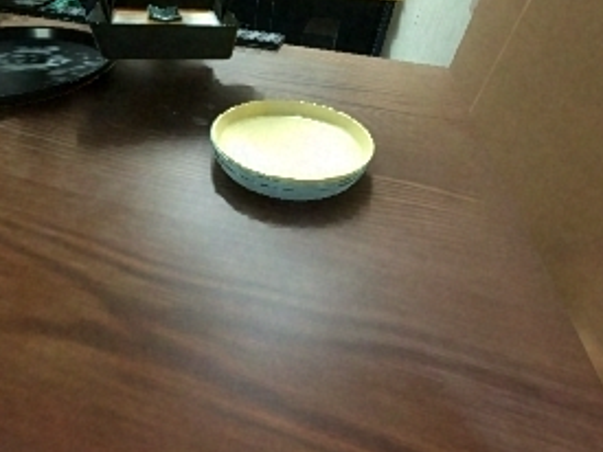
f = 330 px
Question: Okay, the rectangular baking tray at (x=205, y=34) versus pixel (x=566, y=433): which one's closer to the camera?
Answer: Pixel (x=566, y=433)

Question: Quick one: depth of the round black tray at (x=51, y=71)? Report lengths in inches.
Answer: 18.7 inches

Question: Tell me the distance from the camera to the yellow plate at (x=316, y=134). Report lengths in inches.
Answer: 16.8 inches

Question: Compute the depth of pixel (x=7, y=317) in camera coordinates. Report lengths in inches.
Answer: 8.2 inches

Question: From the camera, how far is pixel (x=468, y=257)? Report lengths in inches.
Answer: 13.3 inches

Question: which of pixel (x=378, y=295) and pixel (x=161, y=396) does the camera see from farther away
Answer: Pixel (x=378, y=295)

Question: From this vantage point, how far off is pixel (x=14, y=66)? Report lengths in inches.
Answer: 18.5 inches

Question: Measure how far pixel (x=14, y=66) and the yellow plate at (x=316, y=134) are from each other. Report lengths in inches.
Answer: 21.0 inches

